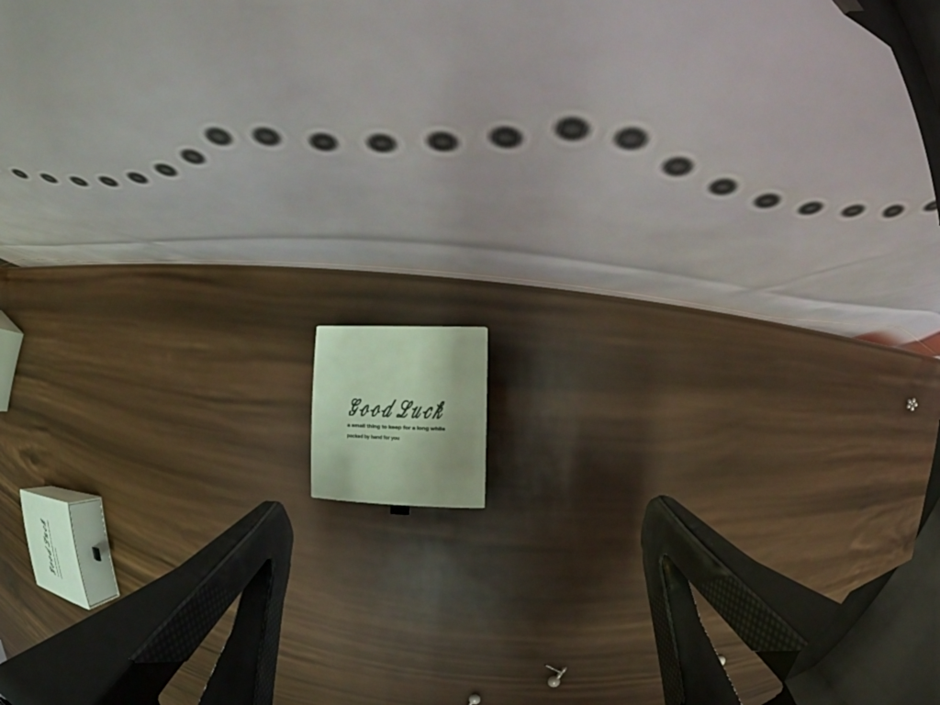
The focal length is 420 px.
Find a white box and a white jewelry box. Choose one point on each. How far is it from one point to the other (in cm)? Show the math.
White box: pixel (373, 442), depth ~ 17.3 cm
White jewelry box: pixel (52, 511), depth ~ 16.7 cm
Offset across the image ~ 25.4 cm
Depth offset = 17.3 - 16.7 = 0.6 cm
Distance = sqrt(offset across the image**2 + depth offset**2) = sqrt(25.4**2 + 0.6**2) = 25.4 cm
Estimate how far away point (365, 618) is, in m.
0.193
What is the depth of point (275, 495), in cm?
20.4
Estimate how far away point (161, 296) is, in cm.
22.2
